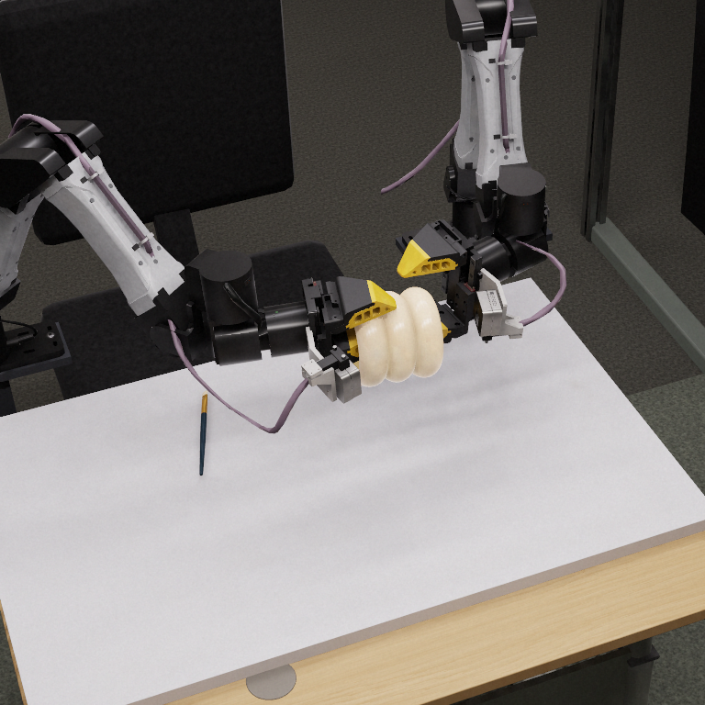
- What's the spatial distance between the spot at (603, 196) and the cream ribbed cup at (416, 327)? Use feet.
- Around 5.3 feet.
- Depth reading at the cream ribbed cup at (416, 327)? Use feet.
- Around 5.4 feet.
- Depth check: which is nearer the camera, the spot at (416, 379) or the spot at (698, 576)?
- The spot at (698, 576).
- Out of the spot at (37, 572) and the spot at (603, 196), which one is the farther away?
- The spot at (603, 196).
